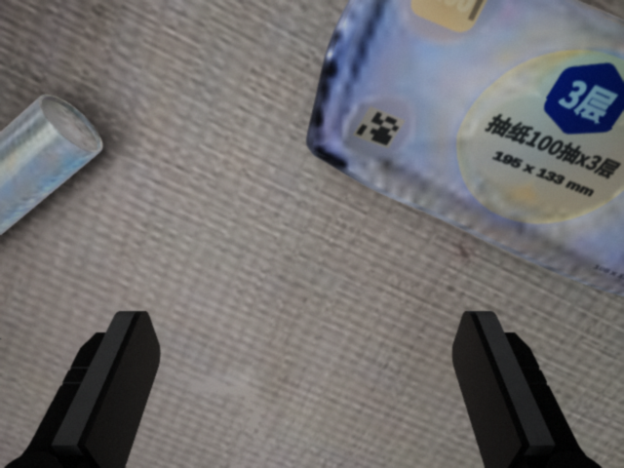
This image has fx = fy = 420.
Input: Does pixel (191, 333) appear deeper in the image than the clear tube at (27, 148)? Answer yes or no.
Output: yes
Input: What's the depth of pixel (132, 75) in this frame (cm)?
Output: 26.6
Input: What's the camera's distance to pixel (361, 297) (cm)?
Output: 31.3
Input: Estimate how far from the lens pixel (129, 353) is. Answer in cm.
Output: 10.2
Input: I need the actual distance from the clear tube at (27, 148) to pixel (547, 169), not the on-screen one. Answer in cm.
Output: 27.6
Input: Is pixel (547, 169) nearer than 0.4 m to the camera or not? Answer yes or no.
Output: yes
